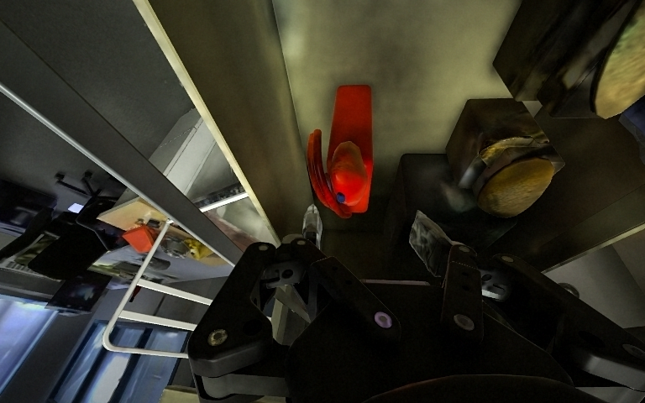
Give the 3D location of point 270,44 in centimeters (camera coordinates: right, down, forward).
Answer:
(-5.2, -15.6, 22.6)

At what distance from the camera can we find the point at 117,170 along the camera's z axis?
7.3 cm

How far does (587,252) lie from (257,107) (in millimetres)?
345

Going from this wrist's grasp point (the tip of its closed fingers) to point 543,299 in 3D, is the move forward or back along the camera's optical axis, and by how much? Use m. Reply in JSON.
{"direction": "back", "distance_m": 0.087}

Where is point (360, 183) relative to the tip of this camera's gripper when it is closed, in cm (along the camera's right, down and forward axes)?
(0.0, -2.8, 0.8)

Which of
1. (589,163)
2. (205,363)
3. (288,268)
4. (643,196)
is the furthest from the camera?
(589,163)

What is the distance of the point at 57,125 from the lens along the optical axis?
2.27 inches

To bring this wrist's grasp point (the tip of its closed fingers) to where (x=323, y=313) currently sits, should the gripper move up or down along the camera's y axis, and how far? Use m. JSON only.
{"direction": "down", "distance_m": 0.026}

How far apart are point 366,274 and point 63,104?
539mm

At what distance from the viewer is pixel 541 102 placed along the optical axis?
19.5cm

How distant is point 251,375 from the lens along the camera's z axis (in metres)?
0.066

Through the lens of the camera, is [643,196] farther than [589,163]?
No

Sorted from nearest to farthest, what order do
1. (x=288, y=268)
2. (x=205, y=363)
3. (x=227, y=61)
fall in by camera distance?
(x=205, y=363) → (x=288, y=268) → (x=227, y=61)

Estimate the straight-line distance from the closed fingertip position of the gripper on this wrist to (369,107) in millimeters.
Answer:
139

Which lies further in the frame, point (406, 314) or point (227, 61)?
point (227, 61)

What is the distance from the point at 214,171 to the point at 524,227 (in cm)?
126.2

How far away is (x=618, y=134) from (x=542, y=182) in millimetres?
64

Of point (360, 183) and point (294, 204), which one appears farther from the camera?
point (294, 204)

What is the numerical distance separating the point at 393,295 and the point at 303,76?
0.914 feet

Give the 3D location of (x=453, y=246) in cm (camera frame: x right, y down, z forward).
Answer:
(7.0, 2.4, 12.1)

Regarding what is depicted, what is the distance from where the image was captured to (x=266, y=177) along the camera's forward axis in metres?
0.231

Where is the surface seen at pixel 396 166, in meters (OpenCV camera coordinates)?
(0.128, -0.060, 0.394)

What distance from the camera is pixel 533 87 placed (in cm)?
19.8

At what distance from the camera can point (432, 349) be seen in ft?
0.227

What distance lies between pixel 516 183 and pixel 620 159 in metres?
0.072

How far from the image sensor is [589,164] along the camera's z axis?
0.730ft

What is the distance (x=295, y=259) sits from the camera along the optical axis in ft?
0.352
